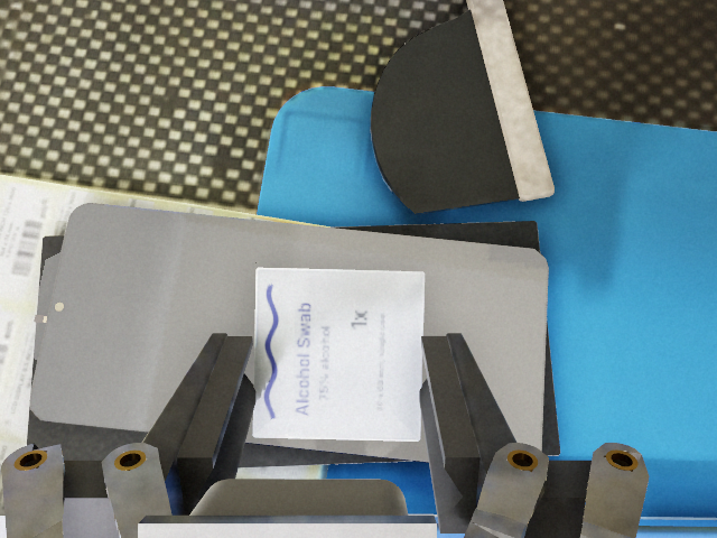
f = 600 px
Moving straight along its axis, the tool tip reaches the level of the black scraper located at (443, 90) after 69 millimeters.
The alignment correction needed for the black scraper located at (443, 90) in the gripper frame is 37 millimeters to the right and 73 millimeters up.
